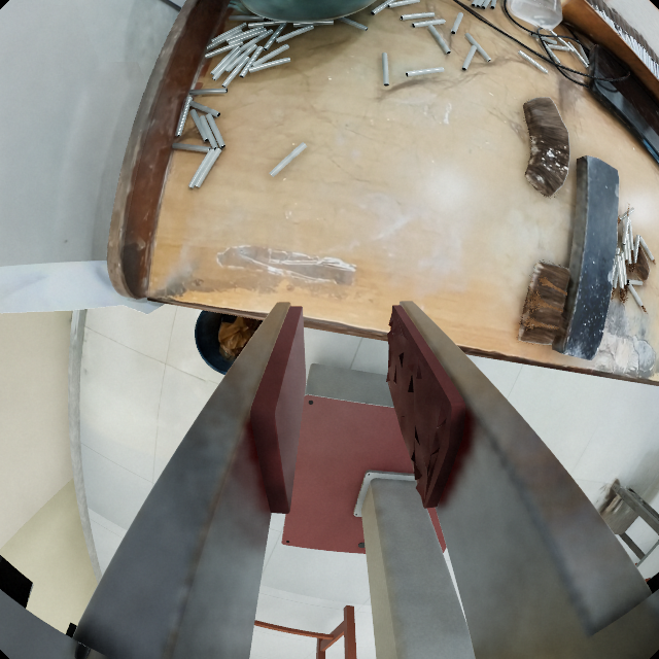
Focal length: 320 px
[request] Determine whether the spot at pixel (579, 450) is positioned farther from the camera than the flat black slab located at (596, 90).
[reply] Yep.
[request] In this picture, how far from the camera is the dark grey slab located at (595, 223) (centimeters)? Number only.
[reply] 17.4
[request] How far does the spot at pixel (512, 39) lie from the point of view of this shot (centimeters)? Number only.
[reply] 15.8
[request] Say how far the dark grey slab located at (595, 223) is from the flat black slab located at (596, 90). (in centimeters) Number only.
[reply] 14.7
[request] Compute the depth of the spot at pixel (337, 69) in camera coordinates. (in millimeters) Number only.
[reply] 173
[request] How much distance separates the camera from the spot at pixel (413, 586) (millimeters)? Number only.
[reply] 445
